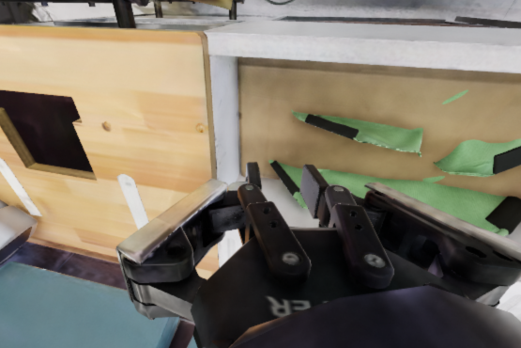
Can you see if pixel x=482, y=136 is left of the fingertips? Answer in JSON.
Answer:
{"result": false}
Need the vertical delta between the gripper's pointing axis and pixel x=482, y=136 in gripper coordinates. (Unit: inches) Answer in JSON. Count up as positive.
Answer:
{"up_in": 0.5}
Is pixel x=482, y=136 still farther away than 4 in along the line the tool tip is pointing? Answer in JSON.
Answer:
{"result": false}
